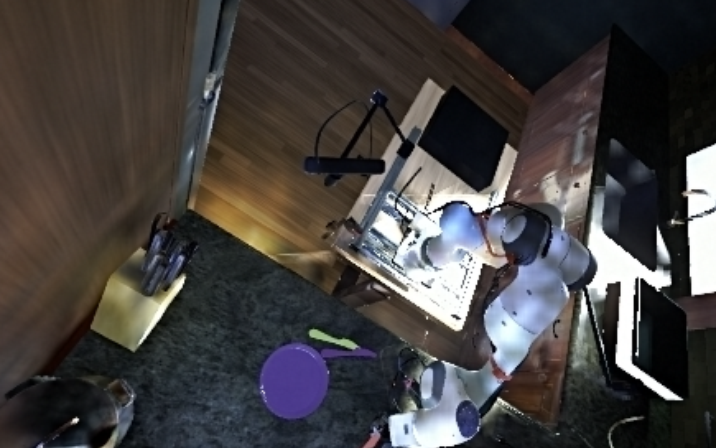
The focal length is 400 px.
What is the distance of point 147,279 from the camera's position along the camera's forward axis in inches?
31.38

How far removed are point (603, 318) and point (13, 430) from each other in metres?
1.919

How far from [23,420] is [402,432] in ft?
2.244

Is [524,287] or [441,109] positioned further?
[441,109]

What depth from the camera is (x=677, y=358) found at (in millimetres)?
1646

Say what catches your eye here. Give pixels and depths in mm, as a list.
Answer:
- shiny silver container [37, 435]: 596 mm
- light wooden knife block [139, 312]: 854 mm

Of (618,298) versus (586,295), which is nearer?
(586,295)

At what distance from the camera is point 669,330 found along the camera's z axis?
1741 millimetres

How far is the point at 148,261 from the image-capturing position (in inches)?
32.45

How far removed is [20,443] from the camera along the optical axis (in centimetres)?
58.7

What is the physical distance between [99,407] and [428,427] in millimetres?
625

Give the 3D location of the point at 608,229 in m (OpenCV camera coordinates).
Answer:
(1.494, 0.036, 2.309)

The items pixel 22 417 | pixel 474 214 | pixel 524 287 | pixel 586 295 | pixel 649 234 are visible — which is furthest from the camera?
pixel 649 234

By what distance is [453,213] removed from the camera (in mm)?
1120

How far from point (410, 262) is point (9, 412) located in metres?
1.061

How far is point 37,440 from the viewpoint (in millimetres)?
594

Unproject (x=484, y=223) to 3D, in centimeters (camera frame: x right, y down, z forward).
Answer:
(36.8, -0.1, 113.2)

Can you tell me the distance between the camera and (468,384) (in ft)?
3.022
